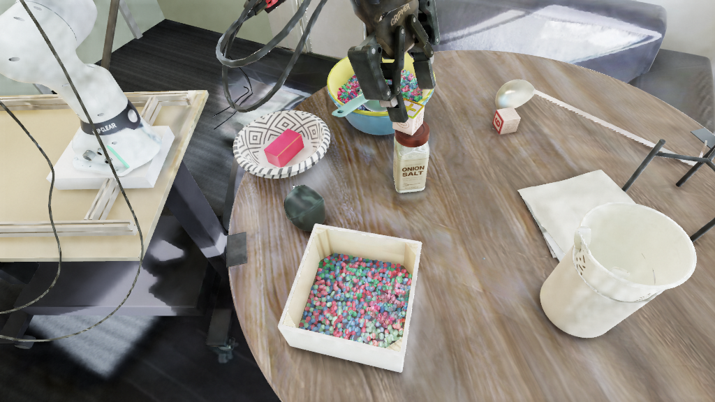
Q: Need the farther of the white mug at (586, 310) and the spot at pixel (210, 250) from the camera.
A: It's the spot at pixel (210, 250).
Q: Need the farther of the spot at pixel (695, 42) and the black stand at (707, 160) from the camera.
A: It's the spot at pixel (695, 42).
Q: Need the farther of the spot at pixel (400, 33) and the spot at pixel (186, 115) from the camera.
A: It's the spot at pixel (186, 115).
Q: Need the farther of the light wooden box at (394, 356) and the spot at pixel (452, 276) from the camera.
A: It's the spot at pixel (452, 276).
